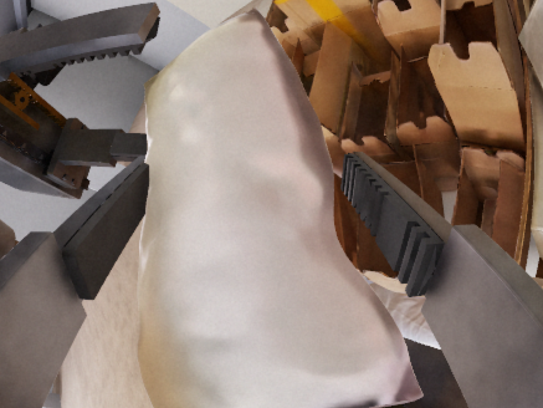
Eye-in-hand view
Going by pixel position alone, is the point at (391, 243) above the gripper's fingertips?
no
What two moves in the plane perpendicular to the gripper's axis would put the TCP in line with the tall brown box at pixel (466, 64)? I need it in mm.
right: 203 mm, then up: 64 mm
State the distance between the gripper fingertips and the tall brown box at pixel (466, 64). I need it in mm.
263 mm
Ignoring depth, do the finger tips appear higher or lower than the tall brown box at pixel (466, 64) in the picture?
lower
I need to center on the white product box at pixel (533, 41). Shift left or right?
right
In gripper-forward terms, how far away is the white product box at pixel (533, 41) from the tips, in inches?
5.1 in
